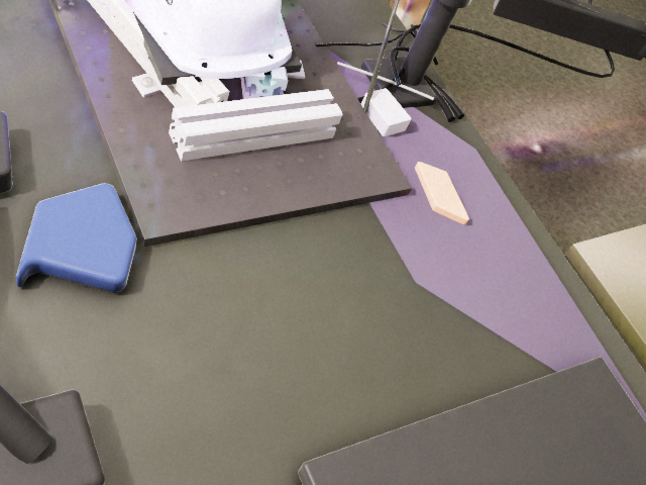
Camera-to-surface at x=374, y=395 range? 694 mm
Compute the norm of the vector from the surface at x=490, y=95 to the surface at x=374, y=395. 1702 mm
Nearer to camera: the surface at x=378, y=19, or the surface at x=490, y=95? the surface at x=378, y=19
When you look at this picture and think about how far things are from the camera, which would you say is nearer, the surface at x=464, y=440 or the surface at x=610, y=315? the surface at x=464, y=440
